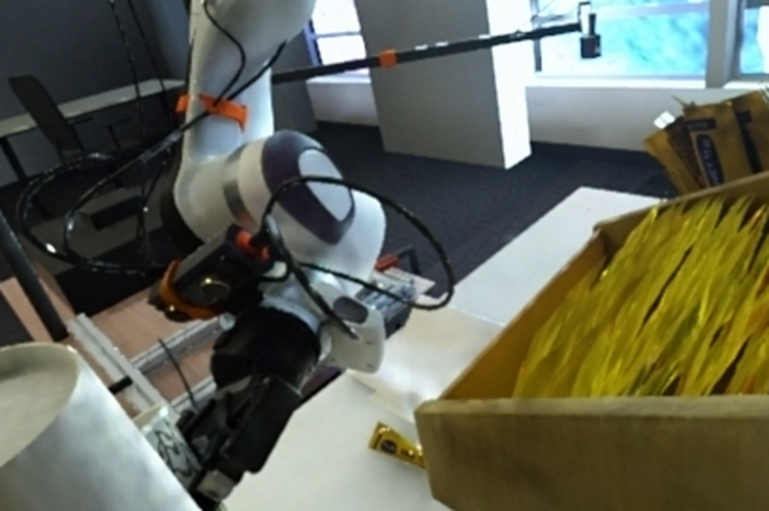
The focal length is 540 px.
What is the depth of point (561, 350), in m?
0.184
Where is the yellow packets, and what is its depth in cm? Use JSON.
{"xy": [602, 340], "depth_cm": 17.9}
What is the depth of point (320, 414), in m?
0.649
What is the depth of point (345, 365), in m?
0.474
